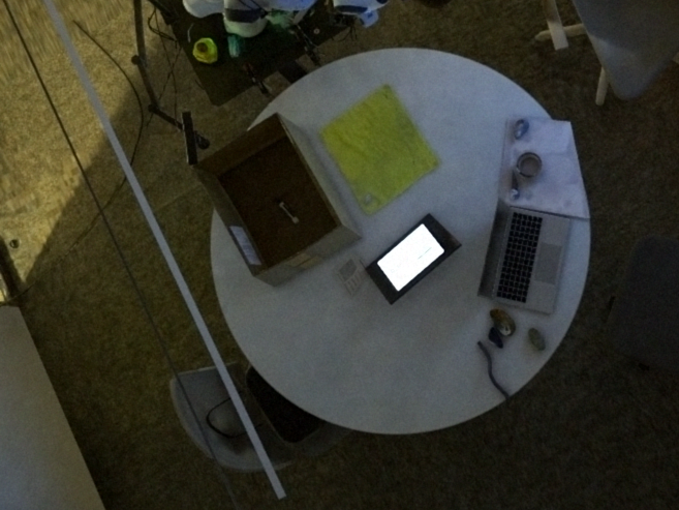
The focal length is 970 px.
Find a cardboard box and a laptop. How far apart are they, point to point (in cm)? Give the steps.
Cardboard box: pixel (273, 241), depth: about 347.9 cm
Laptop: pixel (520, 278), depth: about 328.8 cm
Gap across the image: about 87.4 cm
Depth gap = 347.9 - 328.8 = 19.1 cm
Straight-line distance = sqrt(gap across the image^2 + depth gap^2) = sqrt(87.4^2 + 19.1^2) = 89.5 cm
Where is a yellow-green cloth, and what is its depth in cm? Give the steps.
Pixel: (393, 159)
Opposite edges: (351, 108), (404, 190)
Span in pixels = sqrt((404 - 351)^2 + (190 - 108)^2) = 98 px
True span: about 36.1 cm
Depth = focal length * true span / span in pixels = 970 * 36.1 / 98 = 357.3 cm
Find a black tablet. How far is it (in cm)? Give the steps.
Pixel: (422, 252)
Opposite edges: (377, 287), (446, 228)
Span in pixels = sqrt((446 - 377)^2 + (287 - 228)^2) = 91 px
True span: about 31.0 cm
Depth = focal length * true span / span in pixels = 970 * 31.0 / 91 = 330.4 cm
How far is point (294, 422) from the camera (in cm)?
342.4
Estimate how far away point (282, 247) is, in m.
3.469
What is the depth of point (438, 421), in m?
3.283
